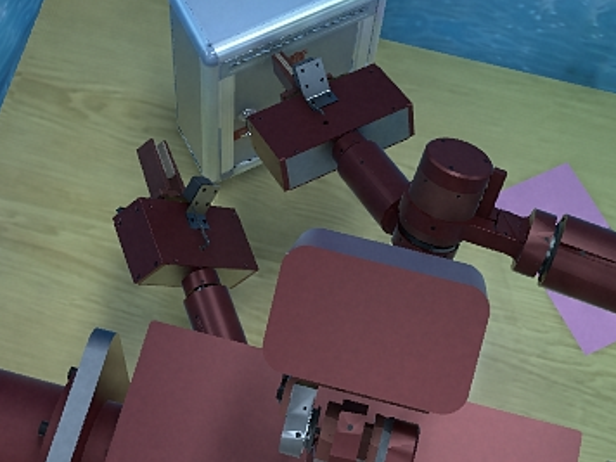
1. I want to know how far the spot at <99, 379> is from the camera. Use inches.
approx. 34.3in
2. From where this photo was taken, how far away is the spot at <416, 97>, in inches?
approx. 64.4in
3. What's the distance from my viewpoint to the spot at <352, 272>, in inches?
approx. 26.6in
